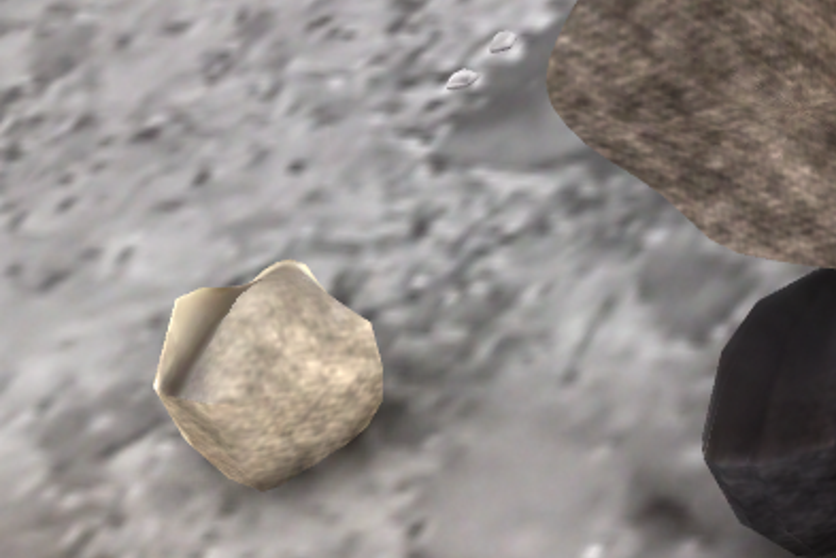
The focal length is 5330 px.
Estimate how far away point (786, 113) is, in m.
0.84
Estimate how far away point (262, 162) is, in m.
1.07
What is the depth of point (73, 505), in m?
1.00
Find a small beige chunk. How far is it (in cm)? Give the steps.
Location: (249, 348)
Endpoints: (176, 425), (355, 313)
Apparent size = √((355 − 176)² + (425 − 313)²) = 211 px
Physical size ≈ 3.9 cm
Depth = focal length × physical size ÷ apparent size = 5330 × 3.9 ÷ 211 = 98.5 cm
